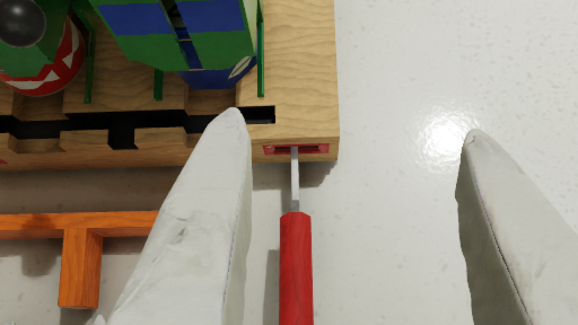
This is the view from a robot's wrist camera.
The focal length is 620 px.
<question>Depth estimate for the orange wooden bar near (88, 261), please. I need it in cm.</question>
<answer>37.0 cm</answer>
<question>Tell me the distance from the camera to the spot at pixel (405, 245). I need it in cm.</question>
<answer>38.7 cm</answer>
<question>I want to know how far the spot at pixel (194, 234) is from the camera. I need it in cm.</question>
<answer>9.4 cm</answer>
